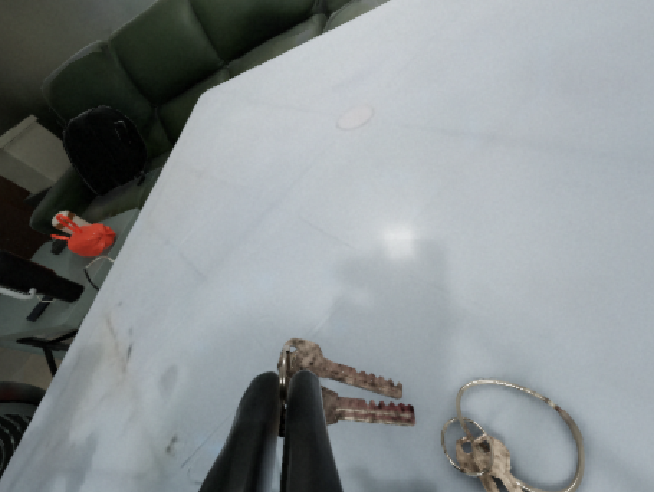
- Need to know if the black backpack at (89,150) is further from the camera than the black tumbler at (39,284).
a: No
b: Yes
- b
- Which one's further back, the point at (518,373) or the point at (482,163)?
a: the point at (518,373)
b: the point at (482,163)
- b
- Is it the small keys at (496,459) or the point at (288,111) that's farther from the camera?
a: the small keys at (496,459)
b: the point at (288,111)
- b
